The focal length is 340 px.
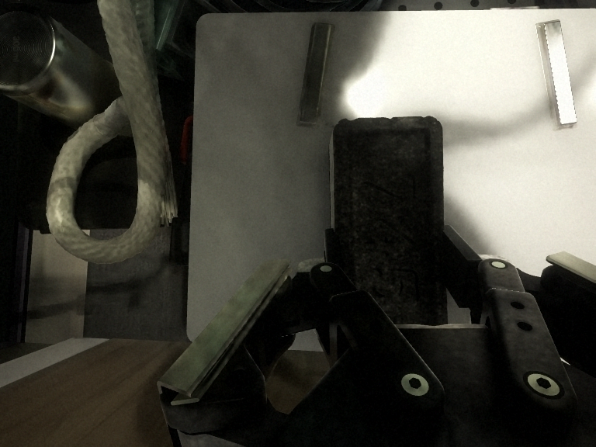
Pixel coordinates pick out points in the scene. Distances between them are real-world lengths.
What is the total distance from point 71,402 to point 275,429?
817mm

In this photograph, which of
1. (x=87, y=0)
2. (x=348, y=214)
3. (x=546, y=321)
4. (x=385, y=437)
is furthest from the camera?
(x=87, y=0)

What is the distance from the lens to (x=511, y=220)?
7.57 inches

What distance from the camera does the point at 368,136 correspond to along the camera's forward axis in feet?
0.513

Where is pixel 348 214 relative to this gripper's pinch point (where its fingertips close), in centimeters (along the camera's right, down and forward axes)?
(-2.0, -1.3, -1.4)

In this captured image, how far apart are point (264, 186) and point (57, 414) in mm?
715

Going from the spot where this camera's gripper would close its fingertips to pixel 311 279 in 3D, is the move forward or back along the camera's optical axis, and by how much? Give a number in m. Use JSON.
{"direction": "back", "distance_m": 0.048}

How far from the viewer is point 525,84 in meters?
0.192

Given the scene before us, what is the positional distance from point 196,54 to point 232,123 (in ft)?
0.155

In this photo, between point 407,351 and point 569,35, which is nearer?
point 407,351

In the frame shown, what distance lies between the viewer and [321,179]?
0.655 ft

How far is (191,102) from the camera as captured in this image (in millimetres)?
260

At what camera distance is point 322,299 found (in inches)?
4.36

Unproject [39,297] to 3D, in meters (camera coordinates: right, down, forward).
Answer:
(-0.883, 0.253, 1.158)

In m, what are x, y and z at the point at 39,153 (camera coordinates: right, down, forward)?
(-0.207, -0.056, 0.273)

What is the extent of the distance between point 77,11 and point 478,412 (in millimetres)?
366

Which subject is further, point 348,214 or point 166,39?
point 166,39

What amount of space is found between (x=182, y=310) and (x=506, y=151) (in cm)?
110.1

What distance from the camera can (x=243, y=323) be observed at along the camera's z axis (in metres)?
0.092

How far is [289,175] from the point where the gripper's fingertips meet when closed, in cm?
6.9

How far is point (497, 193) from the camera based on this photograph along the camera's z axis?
0.193 meters

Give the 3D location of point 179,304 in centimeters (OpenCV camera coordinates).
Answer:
(-39.1, 26.8, 112.1)

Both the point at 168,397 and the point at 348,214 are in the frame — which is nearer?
the point at 168,397

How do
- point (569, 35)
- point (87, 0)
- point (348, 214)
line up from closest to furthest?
point (348, 214) < point (569, 35) < point (87, 0)

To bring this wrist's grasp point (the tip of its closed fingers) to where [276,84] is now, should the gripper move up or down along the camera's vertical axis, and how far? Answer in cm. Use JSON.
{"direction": "up", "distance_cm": 9.1}

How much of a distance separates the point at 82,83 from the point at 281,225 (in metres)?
0.163

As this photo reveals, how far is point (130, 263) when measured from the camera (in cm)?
114.3
